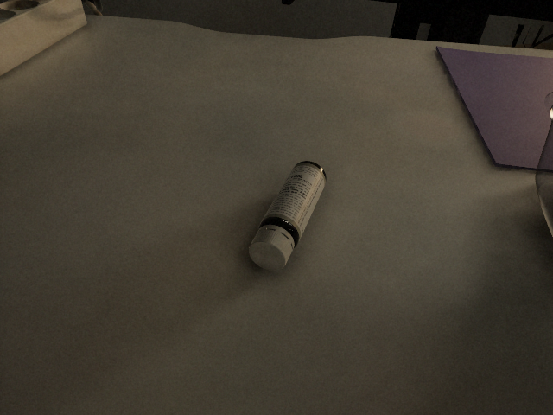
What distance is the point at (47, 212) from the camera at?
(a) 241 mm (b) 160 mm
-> (a)
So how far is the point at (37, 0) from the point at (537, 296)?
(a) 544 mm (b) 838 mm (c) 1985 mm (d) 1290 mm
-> (a)
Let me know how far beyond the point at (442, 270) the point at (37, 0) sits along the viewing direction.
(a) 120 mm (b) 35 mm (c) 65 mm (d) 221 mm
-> (d)
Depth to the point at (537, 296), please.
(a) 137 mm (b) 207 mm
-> (b)
